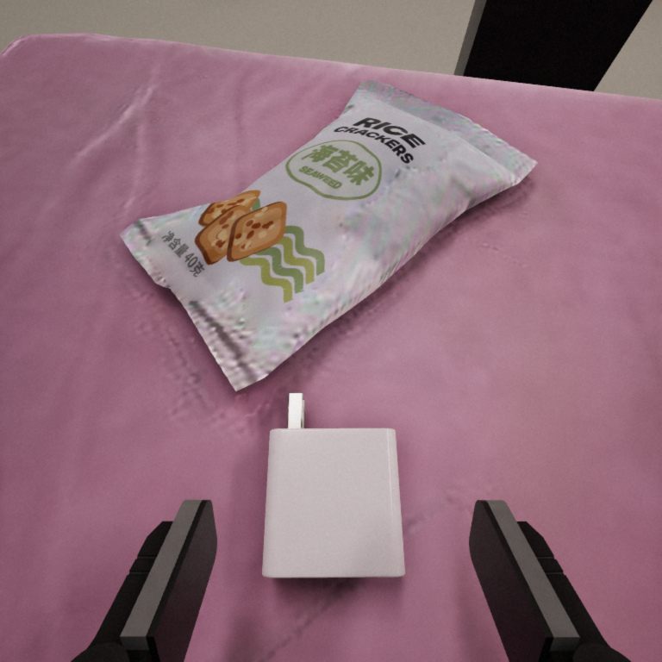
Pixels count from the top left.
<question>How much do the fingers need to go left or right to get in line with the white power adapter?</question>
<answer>left by 0.8 cm</answer>
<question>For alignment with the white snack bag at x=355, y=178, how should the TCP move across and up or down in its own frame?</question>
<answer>right by 0.8 cm, up by 9.3 cm</answer>
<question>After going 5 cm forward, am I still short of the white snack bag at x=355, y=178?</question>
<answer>yep</answer>
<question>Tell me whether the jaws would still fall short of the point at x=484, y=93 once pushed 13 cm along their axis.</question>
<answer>yep</answer>
